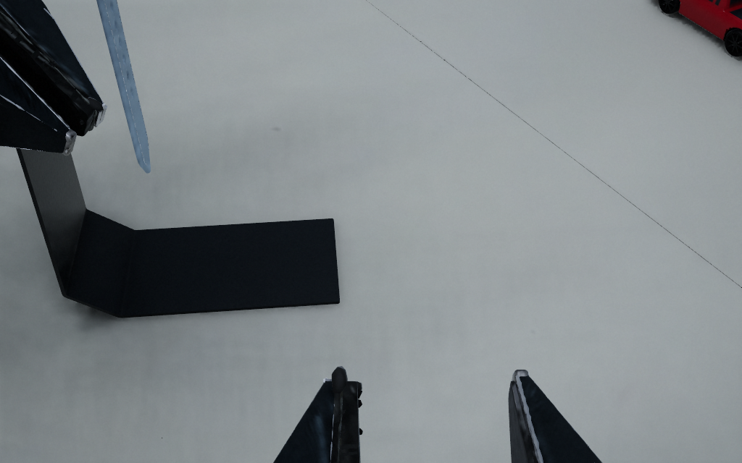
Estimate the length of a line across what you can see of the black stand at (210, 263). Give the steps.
True size: about 12.9 cm
Opposite edges: (39, 221), (339, 296)
Size in the image = sqrt((339 - 39)^2 + (296 - 221)^2) = 309 px
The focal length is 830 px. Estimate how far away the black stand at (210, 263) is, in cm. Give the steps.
Distance = focal length * true size / size in the image = 830 * 12.9 / 309 = 34.7 cm
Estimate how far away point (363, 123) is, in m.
0.464
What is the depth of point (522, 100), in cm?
47.9
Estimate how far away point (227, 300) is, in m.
0.368
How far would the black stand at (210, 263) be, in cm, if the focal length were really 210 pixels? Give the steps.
Distance = focal length * true size / size in the image = 210 * 12.9 / 309 = 8.8 cm
